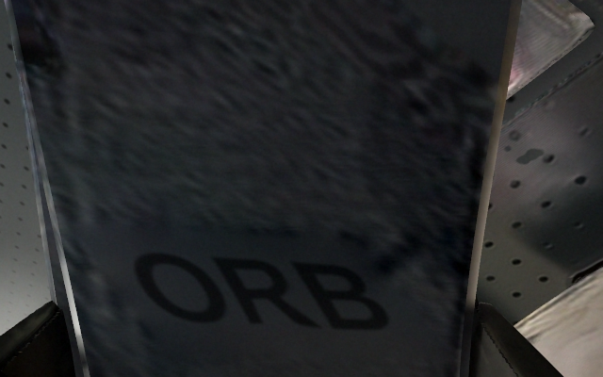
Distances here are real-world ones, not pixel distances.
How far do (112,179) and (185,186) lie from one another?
1.2 cm

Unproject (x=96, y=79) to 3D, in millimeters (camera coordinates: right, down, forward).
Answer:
(-31, -16, 70)

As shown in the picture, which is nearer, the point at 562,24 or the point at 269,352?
the point at 269,352

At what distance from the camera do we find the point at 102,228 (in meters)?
0.079

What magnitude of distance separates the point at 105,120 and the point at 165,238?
22mm

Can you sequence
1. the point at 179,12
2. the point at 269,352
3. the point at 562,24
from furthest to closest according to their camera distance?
the point at 562,24 > the point at 269,352 > the point at 179,12

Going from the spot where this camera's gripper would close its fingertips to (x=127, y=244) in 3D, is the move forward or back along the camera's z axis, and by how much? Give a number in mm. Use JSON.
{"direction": "back", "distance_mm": 22}

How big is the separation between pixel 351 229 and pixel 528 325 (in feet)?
0.755

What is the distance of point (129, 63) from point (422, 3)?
4.4 cm

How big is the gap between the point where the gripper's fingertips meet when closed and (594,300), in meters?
0.203

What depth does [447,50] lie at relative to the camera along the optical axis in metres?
0.070

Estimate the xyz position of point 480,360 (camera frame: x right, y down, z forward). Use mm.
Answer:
(34, 33, 90)

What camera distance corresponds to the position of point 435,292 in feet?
0.279

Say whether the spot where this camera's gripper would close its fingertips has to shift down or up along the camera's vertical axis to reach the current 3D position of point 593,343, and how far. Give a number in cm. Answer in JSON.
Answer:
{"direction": "down", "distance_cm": 4.5}

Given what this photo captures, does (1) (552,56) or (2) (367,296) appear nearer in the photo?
(2) (367,296)

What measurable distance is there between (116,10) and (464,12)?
51 millimetres

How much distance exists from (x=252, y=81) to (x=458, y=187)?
0.038 meters

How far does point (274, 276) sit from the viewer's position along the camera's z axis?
0.083 meters

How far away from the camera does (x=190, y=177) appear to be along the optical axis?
7.6 centimetres

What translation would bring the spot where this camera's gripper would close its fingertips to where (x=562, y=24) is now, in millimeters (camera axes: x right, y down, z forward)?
(128, -105, 114)

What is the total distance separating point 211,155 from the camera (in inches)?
2.95

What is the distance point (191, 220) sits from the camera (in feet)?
0.259

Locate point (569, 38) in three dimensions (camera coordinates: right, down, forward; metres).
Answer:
(0.126, -0.071, 0.219)

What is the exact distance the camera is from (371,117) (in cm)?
7.3

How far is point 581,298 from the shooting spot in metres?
0.240

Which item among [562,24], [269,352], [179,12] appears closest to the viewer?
[179,12]

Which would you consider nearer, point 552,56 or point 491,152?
point 491,152
